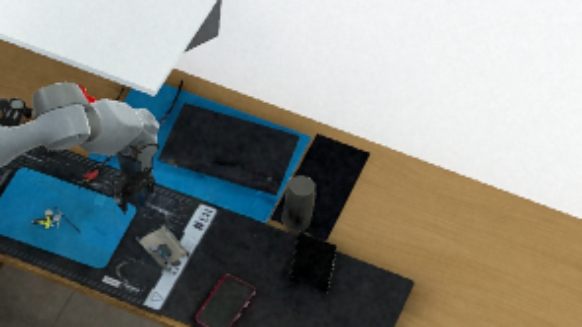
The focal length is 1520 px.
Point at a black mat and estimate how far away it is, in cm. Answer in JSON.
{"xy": [339, 180], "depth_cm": 362.1}
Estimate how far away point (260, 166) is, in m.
3.619
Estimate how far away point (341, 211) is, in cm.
356.5
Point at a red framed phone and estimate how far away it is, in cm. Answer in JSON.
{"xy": [215, 310], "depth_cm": 335.7}
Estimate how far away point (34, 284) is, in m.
4.383
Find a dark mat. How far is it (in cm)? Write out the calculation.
Pixel: (195, 138)
Endpoints: (171, 131), (288, 166)
Span in pixels = sqrt((288 - 171)**2 + (166 - 131)**2) = 122 px
Real span ~ 29.7 cm
Depth = focal length * real span / span in pixels = 1520 * 29.7 / 122 = 370.0 cm
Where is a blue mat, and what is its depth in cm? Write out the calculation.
Pixel: (97, 211)
Endpoints: (1, 197), (121, 239)
Span in pixels = sqrt((121 - 1)**2 + (239 - 197)**2) = 127 px
Real span ~ 30.0 cm
Depth = focal length * real span / span in pixels = 1520 * 30.0 / 127 = 359.1 cm
